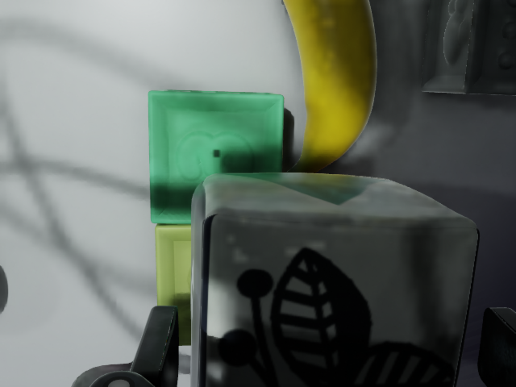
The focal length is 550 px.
* **lateral and vertical end effector move to the yellow banana at (x=328, y=40) (inches; count right and down as positive):** 0.6, -3.3
* **the spot at pixel (x=115, y=142) lateral offset from jaws (inches; use signs: + is right):** -3.3
* **gripper advance to level with the yellow banana at (x=328, y=40) (inches):** 3.5
* **gripper tip distance to the spot at pixel (x=505, y=235) (inches):** 6.7
* **wrist image vertical delta from the tool axis to the spot at pixel (x=115, y=142) (inches; use signs: + is down):** -1.5
